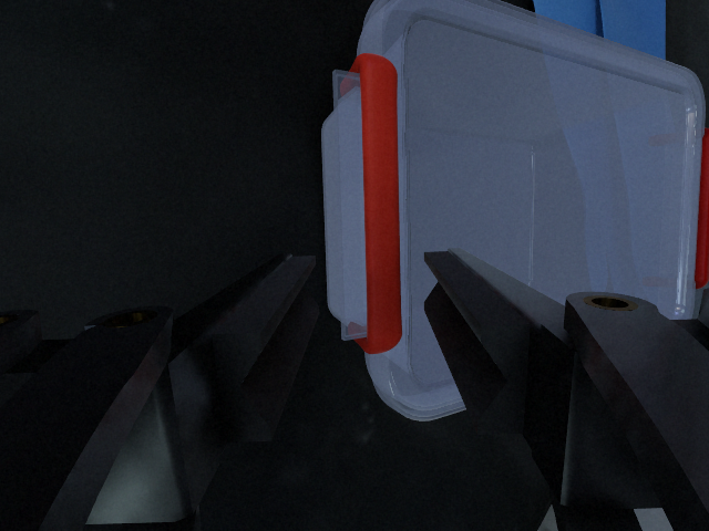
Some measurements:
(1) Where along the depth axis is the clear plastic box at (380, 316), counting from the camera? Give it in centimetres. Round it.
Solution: about 11 cm
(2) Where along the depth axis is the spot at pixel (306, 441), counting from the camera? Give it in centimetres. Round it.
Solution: about 21 cm
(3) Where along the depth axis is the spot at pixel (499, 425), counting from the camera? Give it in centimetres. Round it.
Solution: about 6 cm
